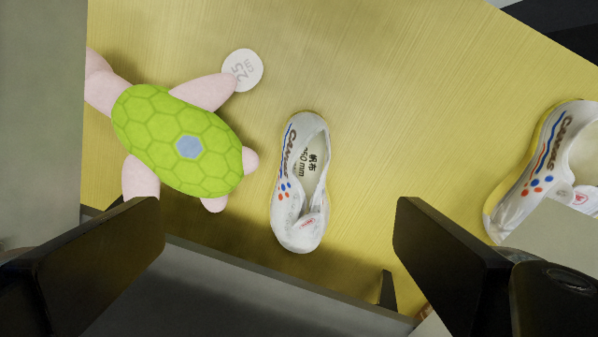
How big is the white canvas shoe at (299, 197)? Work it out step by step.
Real span ≈ 23.3 cm
Endpoints: (299, 110), (299, 253)
Apparent span = 253 - 110 = 143 px
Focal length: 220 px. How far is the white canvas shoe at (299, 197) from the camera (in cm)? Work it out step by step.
Depth = focal length · real span / apparent span = 220 · 23.3 / 143 = 35.8 cm
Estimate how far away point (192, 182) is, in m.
0.264
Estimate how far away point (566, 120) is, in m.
0.288
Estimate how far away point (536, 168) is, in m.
0.317
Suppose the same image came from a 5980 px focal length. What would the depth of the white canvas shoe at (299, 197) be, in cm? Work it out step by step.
Depth = focal length · real span / apparent span = 5980 · 23.3 / 143 = 974.4 cm
